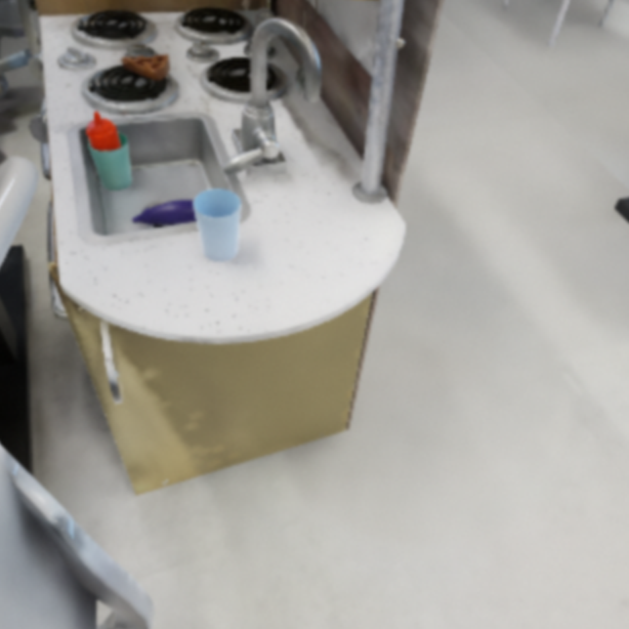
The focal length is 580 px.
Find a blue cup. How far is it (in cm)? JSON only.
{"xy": [216, 210], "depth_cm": 62.3}
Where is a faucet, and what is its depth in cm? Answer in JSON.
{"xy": [304, 39], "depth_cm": 61.8}
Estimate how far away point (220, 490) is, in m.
1.008
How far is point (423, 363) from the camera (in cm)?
126.1
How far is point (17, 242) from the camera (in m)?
1.364
